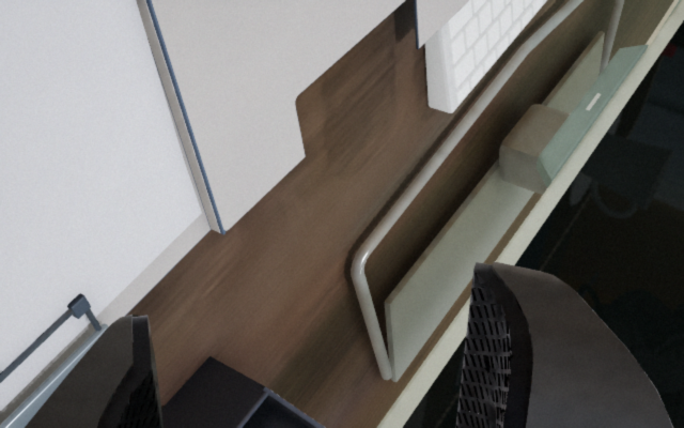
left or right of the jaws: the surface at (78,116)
left
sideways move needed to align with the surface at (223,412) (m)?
0.056 meters to the left
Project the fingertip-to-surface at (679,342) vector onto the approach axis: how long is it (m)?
about 0.260 meters
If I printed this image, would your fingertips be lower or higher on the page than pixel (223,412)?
higher
